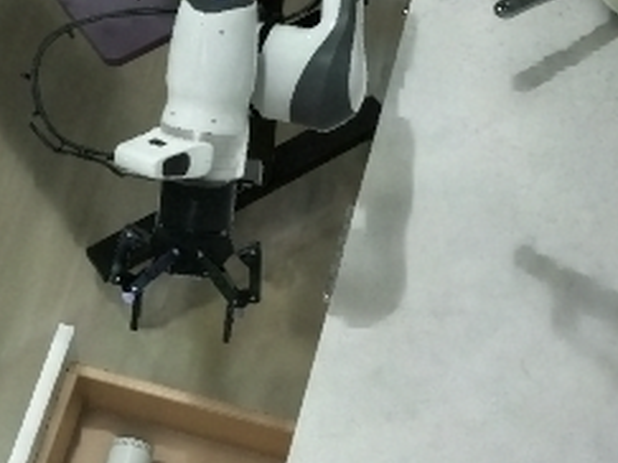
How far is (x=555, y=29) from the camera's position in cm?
201.0

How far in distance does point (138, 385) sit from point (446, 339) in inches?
13.92

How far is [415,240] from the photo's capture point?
6.032 ft

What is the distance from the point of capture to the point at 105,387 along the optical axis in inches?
72.78

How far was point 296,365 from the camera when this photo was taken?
2.806 meters

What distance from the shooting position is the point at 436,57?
1.976 m

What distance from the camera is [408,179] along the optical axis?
1.881 meters

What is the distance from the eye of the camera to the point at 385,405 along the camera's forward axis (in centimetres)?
172.9

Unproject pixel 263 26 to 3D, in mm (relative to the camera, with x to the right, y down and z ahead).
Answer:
(-46, -206, 1602)

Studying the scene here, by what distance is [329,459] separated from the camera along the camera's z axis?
1693mm

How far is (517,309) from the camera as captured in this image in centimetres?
180.2

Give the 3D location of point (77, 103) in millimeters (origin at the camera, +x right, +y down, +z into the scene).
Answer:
(-448, -249, 3063)

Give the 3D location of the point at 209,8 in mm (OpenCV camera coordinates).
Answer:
(-94, -212, 1510)
